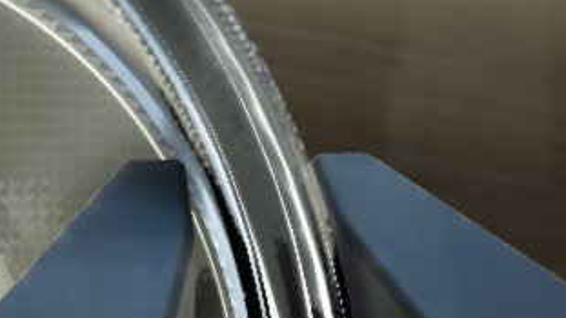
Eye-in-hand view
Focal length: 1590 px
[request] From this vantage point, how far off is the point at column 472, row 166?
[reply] Approximately 295 mm.
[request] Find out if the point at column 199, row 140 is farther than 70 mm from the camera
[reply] Yes.
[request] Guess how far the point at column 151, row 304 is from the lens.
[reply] Approximately 82 mm.
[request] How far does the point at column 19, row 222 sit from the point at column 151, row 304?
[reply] Approximately 43 mm.
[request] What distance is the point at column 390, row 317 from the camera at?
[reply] Approximately 86 mm.
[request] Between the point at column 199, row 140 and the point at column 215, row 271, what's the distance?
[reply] Approximately 29 mm.
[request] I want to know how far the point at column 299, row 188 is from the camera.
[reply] Approximately 91 mm.
